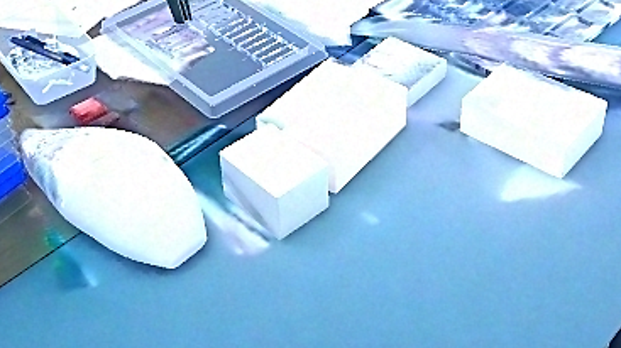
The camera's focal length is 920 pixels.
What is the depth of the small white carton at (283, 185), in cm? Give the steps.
Real span ≈ 13.7 cm
Edge pixels: (232, 143), (317, 213)
Span in pixels = √((317 - 232)² + (213 - 143)²) = 110 px
Distance from the camera = focal length · real span / span in pixels = 920 · 13.7 / 110 = 114.6 cm
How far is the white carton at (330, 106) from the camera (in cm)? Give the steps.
Real span ≈ 14.3 cm
Edge pixels: (303, 79), (377, 153)
Span in pixels = √((377 - 303)² + (153 - 79)²) = 105 px
Distance from the camera = focal length · real span / span in pixels = 920 · 14.3 / 105 = 125.3 cm
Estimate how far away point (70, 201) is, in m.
1.106
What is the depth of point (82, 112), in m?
1.304
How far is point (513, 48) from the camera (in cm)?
136.2
